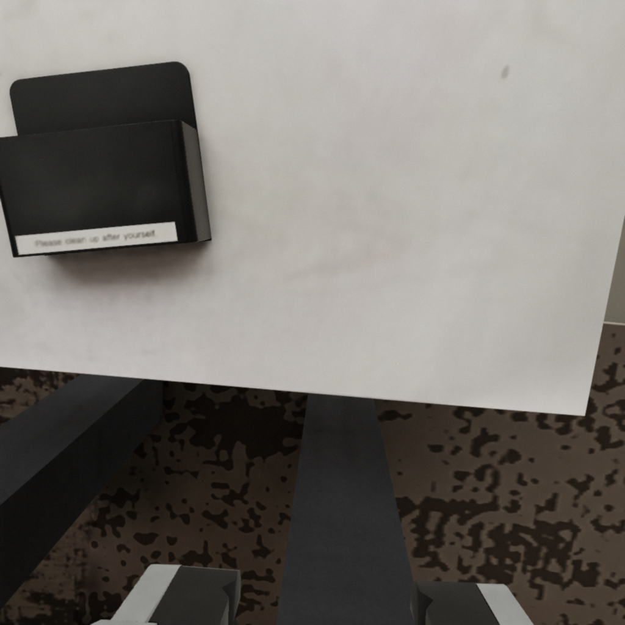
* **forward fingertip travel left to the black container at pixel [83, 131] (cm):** 20
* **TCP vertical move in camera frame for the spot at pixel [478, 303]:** up
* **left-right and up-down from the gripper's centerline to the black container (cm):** left by 14 and up by 16
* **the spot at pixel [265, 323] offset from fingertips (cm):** left by 4, up by 5 and forward by 27
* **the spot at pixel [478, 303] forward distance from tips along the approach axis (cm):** 26
